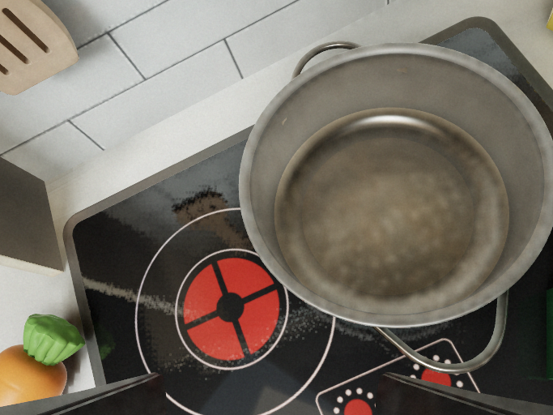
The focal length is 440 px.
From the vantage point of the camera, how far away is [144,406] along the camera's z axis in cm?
9.2

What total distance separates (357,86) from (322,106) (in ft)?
0.063

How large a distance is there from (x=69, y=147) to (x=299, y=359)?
0.184m

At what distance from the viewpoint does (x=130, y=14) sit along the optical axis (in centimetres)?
20.6

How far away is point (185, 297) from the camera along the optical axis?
0.232 meters

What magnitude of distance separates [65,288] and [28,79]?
123 mm

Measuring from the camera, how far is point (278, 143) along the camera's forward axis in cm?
21.4

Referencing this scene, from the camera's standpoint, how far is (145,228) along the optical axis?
0.823ft

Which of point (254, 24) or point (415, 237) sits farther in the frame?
point (254, 24)

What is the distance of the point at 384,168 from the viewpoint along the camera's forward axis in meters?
0.231

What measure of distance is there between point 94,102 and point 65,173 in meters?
0.063

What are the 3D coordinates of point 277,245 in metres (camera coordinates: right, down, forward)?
(0.000, 0.018, 0.215)

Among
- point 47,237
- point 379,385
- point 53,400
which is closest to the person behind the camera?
point 53,400

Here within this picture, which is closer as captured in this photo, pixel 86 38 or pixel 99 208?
pixel 86 38

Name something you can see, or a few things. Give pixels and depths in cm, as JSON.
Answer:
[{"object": "metal pot", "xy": [430, 217], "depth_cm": 21.7}]

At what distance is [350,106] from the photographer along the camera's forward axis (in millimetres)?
230

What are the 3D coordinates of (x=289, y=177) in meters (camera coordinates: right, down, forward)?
(0.007, -0.016, 0.237)

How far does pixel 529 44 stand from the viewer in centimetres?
24.1
